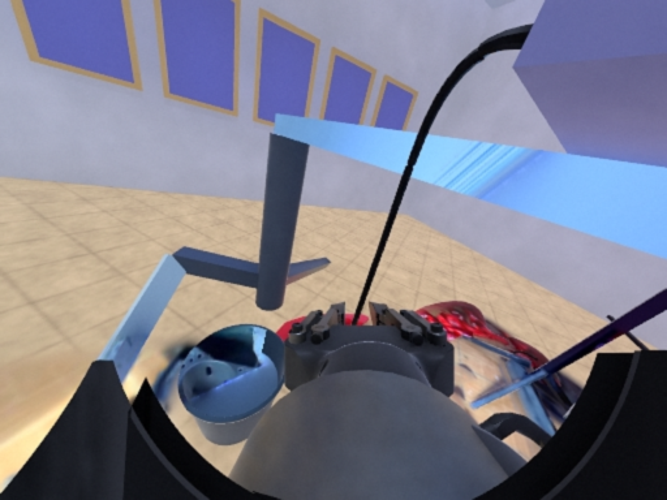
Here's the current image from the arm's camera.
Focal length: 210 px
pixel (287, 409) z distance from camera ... 4.1 centimetres
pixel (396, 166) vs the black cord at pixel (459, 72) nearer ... the black cord at pixel (459, 72)
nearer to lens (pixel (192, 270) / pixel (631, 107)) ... pixel (631, 107)
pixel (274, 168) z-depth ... 50.8 centimetres
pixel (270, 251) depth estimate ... 61.0 centimetres
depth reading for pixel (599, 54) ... 4.5 centimetres
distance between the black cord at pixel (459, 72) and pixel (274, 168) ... 46.9 centimetres
